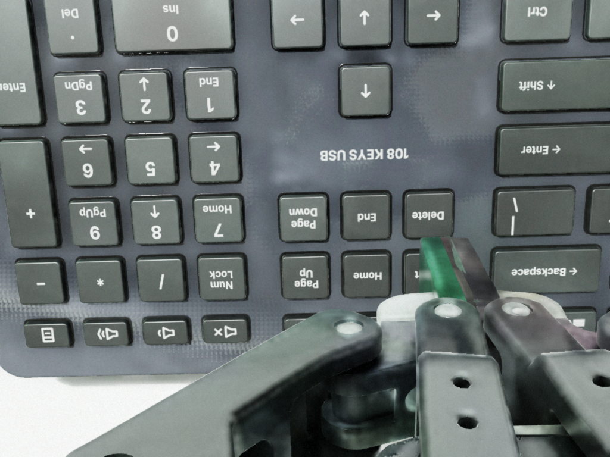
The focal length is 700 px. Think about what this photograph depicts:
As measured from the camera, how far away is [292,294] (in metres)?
0.22

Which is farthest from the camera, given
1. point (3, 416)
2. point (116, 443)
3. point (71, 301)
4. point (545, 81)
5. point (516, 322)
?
point (3, 416)

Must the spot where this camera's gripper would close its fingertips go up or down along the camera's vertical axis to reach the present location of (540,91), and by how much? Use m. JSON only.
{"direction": "up", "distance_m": 0.051}

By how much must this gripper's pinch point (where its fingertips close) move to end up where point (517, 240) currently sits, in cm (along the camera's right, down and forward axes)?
(3.3, -0.8, 4.9)

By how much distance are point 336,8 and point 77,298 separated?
0.12 metres

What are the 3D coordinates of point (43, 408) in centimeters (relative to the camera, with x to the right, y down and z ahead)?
(-10.0, 6.9, 27.0)

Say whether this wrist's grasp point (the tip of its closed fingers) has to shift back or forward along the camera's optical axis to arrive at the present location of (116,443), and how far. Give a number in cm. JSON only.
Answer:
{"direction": "back", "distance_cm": 7.9}

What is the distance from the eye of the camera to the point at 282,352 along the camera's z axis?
0.11 m

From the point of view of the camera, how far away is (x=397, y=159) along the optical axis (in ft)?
0.70

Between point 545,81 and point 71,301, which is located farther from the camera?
point 71,301

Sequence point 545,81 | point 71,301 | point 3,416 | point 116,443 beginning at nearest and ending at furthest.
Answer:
point 116,443
point 545,81
point 71,301
point 3,416

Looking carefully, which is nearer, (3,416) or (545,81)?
(545,81)

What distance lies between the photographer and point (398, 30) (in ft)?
0.67

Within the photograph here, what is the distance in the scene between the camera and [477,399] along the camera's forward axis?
9.3 centimetres

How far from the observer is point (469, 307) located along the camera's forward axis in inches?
4.97

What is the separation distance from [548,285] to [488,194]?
3.5 centimetres

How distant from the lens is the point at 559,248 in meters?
0.22

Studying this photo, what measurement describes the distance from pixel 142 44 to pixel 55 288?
82 mm

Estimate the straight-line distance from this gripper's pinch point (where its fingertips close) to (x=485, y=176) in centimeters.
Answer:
5.6

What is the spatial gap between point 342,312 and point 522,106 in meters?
0.11

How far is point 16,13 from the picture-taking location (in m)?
0.20

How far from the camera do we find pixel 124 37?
20.4 cm

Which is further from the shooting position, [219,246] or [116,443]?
[219,246]

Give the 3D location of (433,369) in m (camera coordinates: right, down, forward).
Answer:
(0.018, 0.020, 0.099)

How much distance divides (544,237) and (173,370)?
0.419ft

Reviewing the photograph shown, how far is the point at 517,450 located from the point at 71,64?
0.17 metres

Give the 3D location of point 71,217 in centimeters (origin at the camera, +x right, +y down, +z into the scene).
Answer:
(-7.2, -0.3, 21.8)
